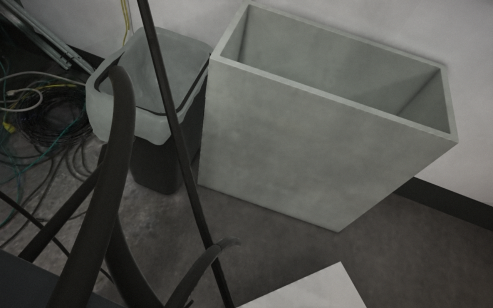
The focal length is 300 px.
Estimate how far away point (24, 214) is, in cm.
26.2
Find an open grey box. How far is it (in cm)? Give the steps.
Position in the image: (287, 120)
Edges: (206, 87), (432, 162)
Span in pixels = √((432 - 206)² + (162 - 87)²) = 238 px
Real span ≈ 62.2 cm
Depth = focal length · real span / span in pixels = 300 · 62.2 / 238 = 78.4 cm
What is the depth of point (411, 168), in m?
0.810
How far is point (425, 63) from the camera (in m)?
0.856
